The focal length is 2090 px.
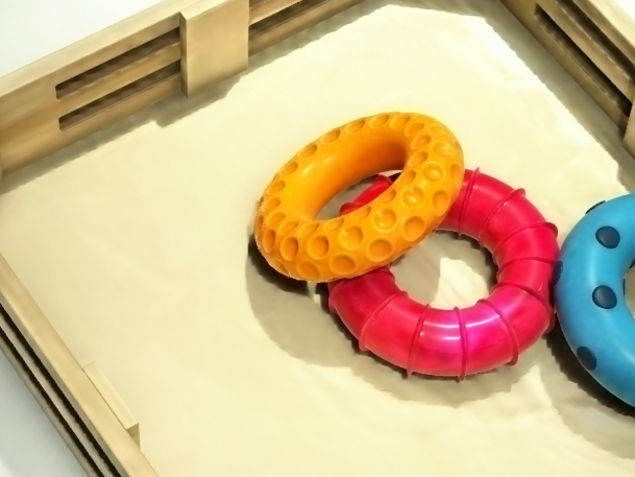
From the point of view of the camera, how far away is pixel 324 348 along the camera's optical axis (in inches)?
32.30

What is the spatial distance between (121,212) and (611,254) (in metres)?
0.20

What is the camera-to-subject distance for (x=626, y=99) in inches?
34.81

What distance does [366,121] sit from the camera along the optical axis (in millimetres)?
842

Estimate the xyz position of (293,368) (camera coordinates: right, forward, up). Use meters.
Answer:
(-0.009, 0.814, -0.051)

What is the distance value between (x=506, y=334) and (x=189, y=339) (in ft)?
0.41

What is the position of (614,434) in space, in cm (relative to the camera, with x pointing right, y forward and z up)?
(11.4, 80.3, -7.5)

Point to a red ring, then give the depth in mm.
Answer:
(521, 262), 815 mm

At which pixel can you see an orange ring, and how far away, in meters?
(302,244), 0.796 meters

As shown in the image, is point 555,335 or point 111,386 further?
point 555,335

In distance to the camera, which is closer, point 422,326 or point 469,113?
point 422,326

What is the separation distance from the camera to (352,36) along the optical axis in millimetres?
913

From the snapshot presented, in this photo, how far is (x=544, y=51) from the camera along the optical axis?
35.89 inches

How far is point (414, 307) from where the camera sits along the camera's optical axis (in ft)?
2.63

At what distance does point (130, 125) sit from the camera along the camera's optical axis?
88.0cm

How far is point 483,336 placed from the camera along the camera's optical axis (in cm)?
79.6

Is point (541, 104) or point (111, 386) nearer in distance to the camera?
point (111, 386)

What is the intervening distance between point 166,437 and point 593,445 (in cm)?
16.4
